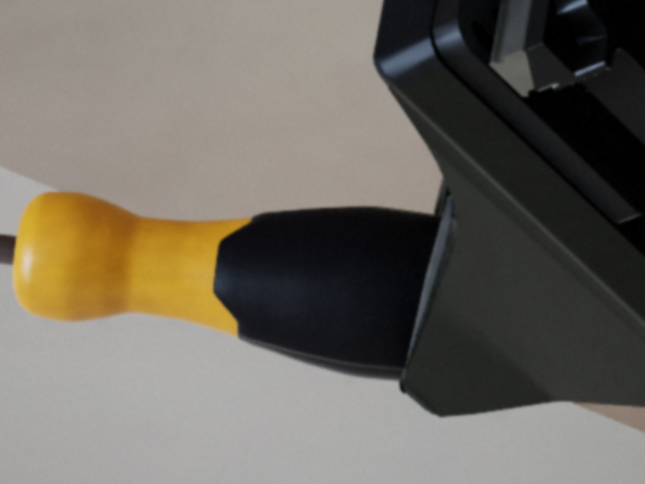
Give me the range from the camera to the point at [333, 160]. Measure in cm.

142.2 centimetres

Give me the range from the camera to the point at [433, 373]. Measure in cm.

62.7 centimetres

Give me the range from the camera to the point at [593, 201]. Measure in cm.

55.0 centimetres

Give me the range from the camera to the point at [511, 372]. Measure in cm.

61.8 centimetres

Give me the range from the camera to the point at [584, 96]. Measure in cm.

54.9 centimetres

